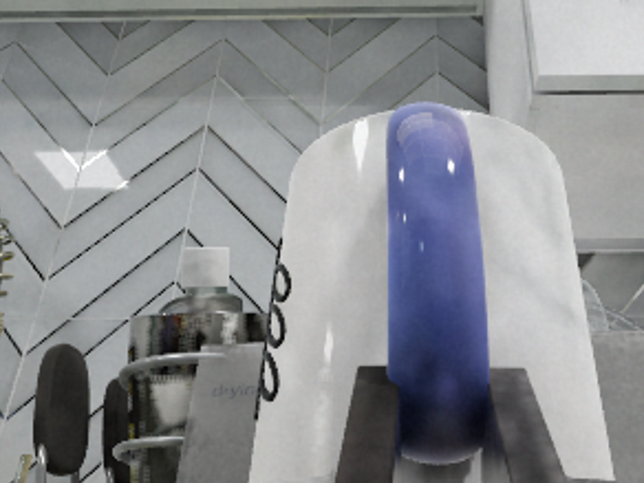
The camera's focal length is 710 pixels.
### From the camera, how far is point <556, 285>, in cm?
15.7 cm

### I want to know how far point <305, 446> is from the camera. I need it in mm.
145 mm

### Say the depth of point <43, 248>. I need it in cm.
88.3 cm

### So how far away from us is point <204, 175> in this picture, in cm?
89.8 cm

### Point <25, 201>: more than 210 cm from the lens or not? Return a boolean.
False

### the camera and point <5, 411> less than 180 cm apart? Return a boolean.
True

